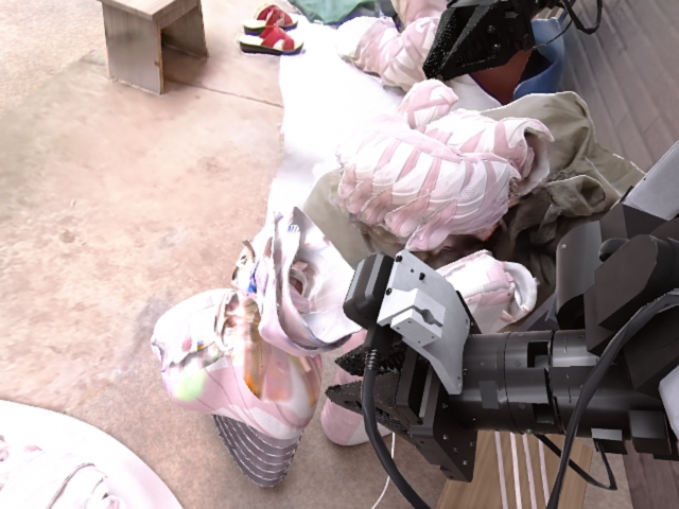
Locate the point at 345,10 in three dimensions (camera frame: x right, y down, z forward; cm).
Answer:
(2.4, -98.6, 182.7)

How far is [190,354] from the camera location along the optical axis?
559mm

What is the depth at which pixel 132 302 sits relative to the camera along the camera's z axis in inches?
36.36

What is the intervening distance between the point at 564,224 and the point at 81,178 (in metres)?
1.092

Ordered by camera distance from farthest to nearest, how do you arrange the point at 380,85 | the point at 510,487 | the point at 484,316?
the point at 380,85 > the point at 510,487 > the point at 484,316

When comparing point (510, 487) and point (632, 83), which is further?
point (632, 83)

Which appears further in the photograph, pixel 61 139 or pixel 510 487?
pixel 61 139

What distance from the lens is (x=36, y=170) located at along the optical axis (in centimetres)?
110.0

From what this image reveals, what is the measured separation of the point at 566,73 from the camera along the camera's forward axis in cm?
172.0

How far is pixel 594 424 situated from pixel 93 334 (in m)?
0.880

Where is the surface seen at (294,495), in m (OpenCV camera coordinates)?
(-0.076, 0.408, 0.766)

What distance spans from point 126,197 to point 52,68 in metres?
0.620

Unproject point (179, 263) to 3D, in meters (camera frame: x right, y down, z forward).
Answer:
(-0.354, 0.020, 1.004)

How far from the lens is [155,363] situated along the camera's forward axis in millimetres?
857

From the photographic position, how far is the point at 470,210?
0.688 m

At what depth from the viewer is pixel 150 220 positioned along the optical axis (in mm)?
1062

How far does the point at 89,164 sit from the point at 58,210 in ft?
0.542

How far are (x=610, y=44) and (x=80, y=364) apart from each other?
1.730m

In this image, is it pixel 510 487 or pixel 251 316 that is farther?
pixel 510 487

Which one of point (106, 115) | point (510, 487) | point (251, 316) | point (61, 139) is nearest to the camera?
point (251, 316)

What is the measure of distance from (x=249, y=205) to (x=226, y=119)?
1.170ft

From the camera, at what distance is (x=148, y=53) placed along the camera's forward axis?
1286 mm

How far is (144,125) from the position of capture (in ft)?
4.169
